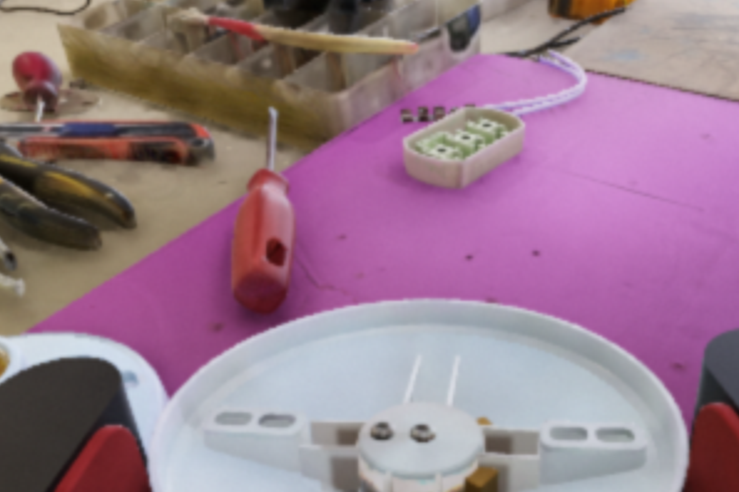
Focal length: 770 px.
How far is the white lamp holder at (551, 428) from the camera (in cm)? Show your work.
Physical size ≈ 11.2 cm
Opposite edges: (149, 472), (686, 472)
Size in pixels = 686 - 149 = 537 px
Depth = focal length * physical size / size in pixels = 770 * 11.2 / 537 = 16.1 cm
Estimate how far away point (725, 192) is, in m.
0.405
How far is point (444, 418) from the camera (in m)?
0.180
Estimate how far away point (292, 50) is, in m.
0.525
